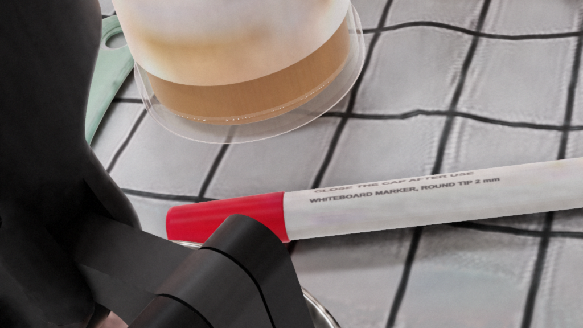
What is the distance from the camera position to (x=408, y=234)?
34.6cm

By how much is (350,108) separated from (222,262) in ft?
0.808

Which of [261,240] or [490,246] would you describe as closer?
[261,240]

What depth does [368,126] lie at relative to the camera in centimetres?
38.7

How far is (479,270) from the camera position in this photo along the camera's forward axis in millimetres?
329

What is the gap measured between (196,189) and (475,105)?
0.099 meters

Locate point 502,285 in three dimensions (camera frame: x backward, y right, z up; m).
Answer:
(-0.323, 0.061, -0.035)

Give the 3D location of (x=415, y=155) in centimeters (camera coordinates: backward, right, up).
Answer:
(-36.8, 4.1, 0.3)

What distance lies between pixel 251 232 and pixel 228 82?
220mm

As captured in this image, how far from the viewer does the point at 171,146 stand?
399 millimetres

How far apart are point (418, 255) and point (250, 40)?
0.089 m

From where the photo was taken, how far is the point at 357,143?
382mm

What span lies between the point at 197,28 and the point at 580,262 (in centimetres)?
13.9

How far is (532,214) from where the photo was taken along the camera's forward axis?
1.123 feet

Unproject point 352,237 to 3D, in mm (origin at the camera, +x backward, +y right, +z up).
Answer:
(-350, 19, -23)

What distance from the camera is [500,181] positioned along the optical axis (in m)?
0.332

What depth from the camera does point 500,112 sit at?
0.378 m

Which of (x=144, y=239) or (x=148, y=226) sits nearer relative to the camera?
(x=144, y=239)

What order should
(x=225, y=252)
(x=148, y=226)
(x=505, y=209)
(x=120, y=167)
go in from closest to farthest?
(x=225, y=252) → (x=505, y=209) → (x=148, y=226) → (x=120, y=167)

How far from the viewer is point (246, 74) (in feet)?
1.219

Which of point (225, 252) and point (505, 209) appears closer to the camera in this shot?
point (225, 252)

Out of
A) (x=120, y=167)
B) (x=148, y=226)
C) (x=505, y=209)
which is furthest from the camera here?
(x=120, y=167)

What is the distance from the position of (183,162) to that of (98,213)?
22.1cm
